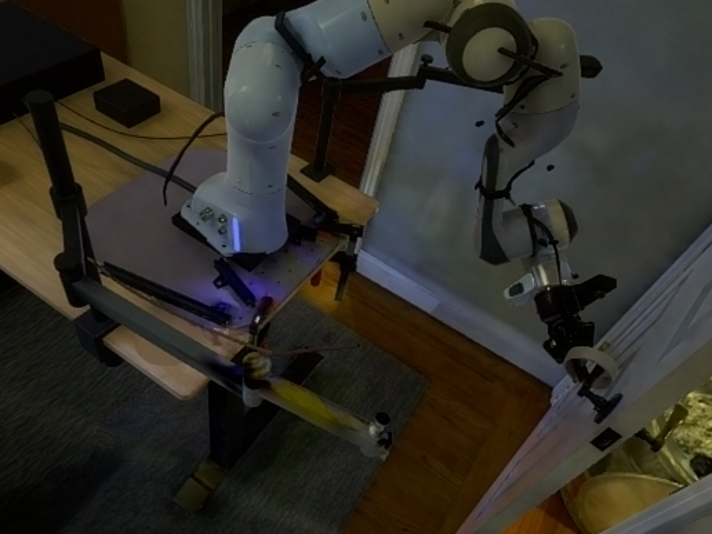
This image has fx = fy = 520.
Operator: The point at [135, 392] is further than the point at [518, 210] by how much in feet?
Robot: about 2.2 ft
Operator: How far from the point at [135, 392] is the point at [518, 210] in feet?
Robot: about 4.4 ft
Operator: Give the depth of the point at [501, 6] relative to the camera. Measure in feet.
Robot: about 2.3 ft
Operator: the point at [533, 239] or the point at [282, 413] nearer to camera
Robot: the point at [533, 239]
Operator: What depth would a depth sensor at the camera report for the point at [403, 366] in feet?
Robot: about 6.4 ft
Operator: For this image, determine the depth of the point at [687, 106]. Measure in feet.
Robot: about 4.3 ft
